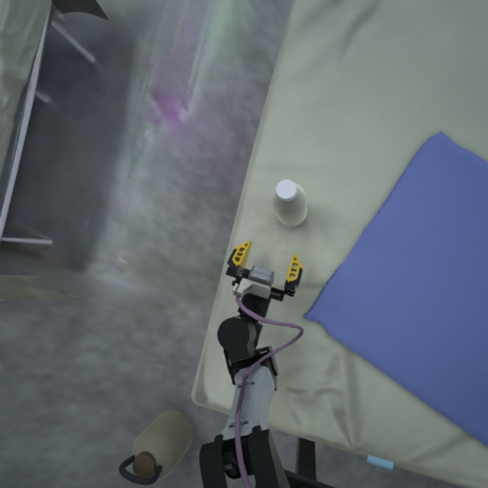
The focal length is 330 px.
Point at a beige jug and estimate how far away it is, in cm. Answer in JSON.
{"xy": [171, 445], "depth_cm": 106.1}
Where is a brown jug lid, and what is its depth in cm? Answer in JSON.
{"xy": [148, 463], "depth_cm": 100.3}
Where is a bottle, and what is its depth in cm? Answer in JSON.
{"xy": [291, 203], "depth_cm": 59.8}
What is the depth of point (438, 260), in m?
0.684
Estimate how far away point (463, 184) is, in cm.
69.2
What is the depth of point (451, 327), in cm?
66.6
